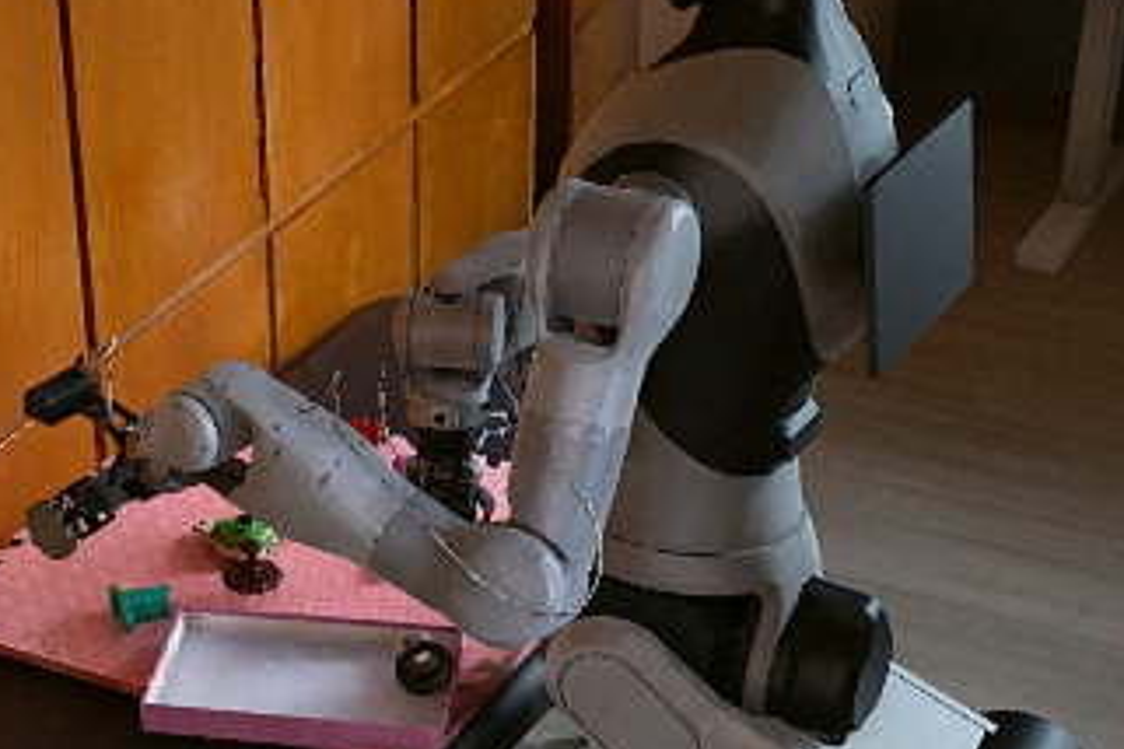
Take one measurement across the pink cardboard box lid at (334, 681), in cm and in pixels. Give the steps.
Actual size ≈ 30.1 cm
Endpoints: (154, 665), (450, 692)
Apparent size = √((450 − 154)² + (692 − 665)²) = 297 px
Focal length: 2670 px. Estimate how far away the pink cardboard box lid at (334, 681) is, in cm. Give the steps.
Distance from the camera = focal length × actual size ÷ apparent size = 2670 × 30.1 ÷ 297 = 270.6 cm
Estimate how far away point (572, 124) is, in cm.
390.2
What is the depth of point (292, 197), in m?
3.338
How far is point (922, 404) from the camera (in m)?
4.228
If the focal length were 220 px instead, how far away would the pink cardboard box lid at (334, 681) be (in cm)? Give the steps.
Distance from the camera = focal length × actual size ÷ apparent size = 220 × 30.1 ÷ 297 = 22.3 cm
